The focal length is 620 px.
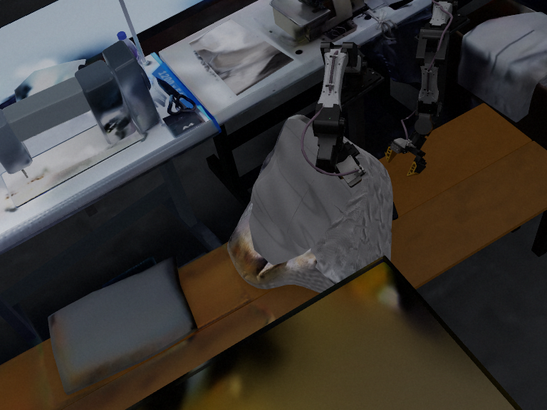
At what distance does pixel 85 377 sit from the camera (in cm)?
193.0

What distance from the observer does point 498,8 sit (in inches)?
107.09

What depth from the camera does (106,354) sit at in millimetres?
1963

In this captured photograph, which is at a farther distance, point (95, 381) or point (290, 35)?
point (290, 35)

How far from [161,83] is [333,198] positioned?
34.12 inches

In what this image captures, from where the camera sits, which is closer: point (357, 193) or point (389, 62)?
point (357, 193)

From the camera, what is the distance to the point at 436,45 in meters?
1.98

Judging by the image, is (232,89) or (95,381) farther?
(232,89)

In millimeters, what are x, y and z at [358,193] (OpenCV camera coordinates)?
(251, -35, 1813)

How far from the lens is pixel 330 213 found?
189.4 centimetres

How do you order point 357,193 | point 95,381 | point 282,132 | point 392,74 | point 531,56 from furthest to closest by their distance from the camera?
point 392,74, point 531,56, point 282,132, point 95,381, point 357,193

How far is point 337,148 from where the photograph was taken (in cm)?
172.6

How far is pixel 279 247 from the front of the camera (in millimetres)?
2035

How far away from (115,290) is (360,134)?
104.9cm

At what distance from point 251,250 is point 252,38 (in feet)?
2.90

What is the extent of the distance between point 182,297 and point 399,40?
4.323ft

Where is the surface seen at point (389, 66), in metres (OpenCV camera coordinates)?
(0.476, -0.566, 2.514)

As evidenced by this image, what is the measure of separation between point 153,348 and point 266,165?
751 millimetres

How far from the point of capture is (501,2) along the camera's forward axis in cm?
270.2

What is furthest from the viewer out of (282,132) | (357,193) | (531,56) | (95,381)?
(531,56)

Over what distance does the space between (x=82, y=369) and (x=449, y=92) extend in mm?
1967

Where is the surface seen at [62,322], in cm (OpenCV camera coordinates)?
(-70.8, 39.3, 206.5)

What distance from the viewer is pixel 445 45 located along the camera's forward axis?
1.95 metres
